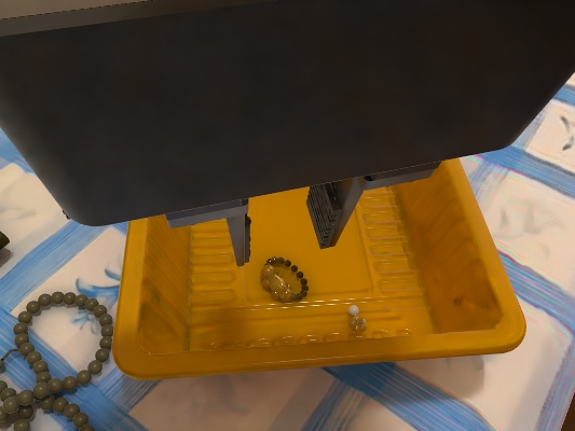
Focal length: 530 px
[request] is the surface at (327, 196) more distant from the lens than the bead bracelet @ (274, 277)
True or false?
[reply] False
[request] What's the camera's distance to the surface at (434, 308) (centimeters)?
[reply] Somewhere near 34.6 centimeters.
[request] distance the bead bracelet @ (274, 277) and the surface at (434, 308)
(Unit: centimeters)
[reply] Just about 10.7 centimeters.
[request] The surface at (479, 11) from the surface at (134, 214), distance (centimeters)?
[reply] It comes to 9.8 centimeters.
